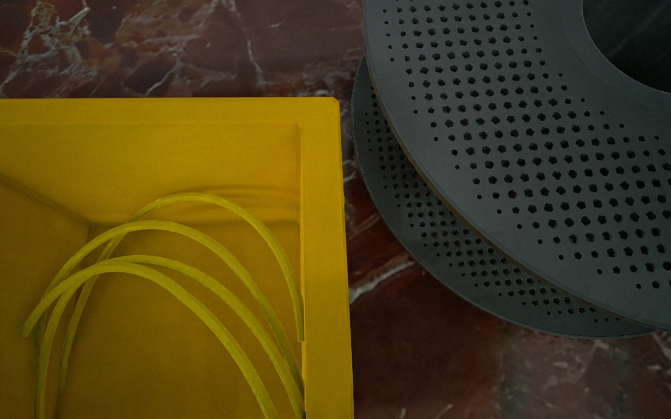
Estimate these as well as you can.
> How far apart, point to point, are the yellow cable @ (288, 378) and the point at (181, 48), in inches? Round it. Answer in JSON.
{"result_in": 7}
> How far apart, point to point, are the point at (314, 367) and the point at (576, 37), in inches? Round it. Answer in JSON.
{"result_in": 5}
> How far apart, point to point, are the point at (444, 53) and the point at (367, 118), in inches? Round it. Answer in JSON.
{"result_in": 3}
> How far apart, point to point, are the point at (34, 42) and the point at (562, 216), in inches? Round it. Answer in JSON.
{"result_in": 10}
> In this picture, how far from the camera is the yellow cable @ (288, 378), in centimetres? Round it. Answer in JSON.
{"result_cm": 10}
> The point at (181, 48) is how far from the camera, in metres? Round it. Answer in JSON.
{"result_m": 0.20}
